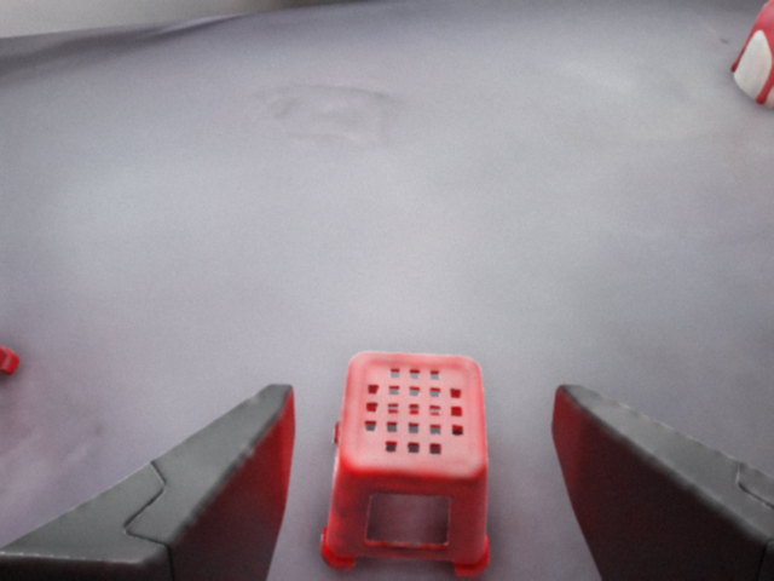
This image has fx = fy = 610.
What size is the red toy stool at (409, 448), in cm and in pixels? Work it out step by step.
Real span ≈ 4.5 cm
Edges: (404, 557), (415, 353)
Span in the image = sqrt((415 - 404)^2 + (557 - 353)^2) = 204 px
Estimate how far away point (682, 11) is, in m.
0.343
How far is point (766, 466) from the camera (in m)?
0.157
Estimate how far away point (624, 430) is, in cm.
8.5
